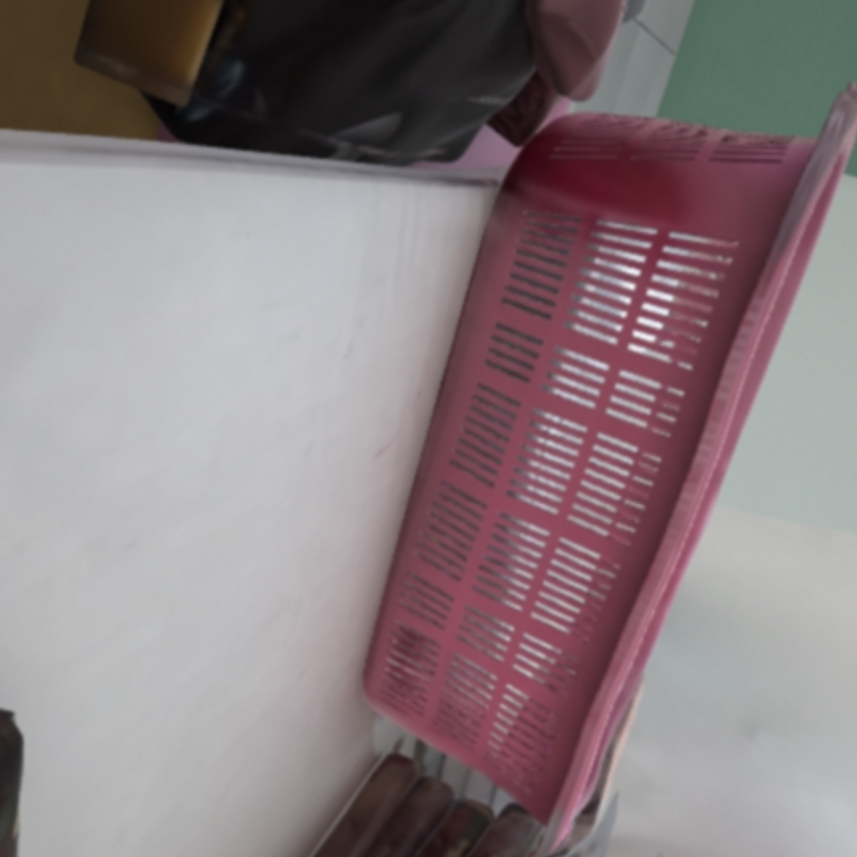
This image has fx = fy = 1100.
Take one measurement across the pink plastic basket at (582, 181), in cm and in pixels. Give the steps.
Real span ≈ 42.0 cm
Edges: (446, 754), (694, 124)
Span in the image = √((694 − 446)² + (754 − 124)²) = 677 px
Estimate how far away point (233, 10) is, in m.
0.446
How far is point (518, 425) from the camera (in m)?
0.650
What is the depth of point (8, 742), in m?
0.316
